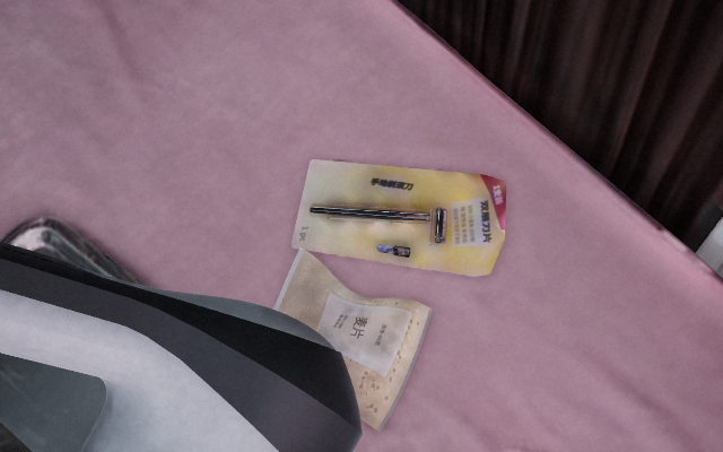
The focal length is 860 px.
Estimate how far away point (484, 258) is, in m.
0.76
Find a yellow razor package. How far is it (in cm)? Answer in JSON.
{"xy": [471, 206], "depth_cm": 78.7}
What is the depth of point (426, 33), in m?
0.88
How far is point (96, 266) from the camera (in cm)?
77.2
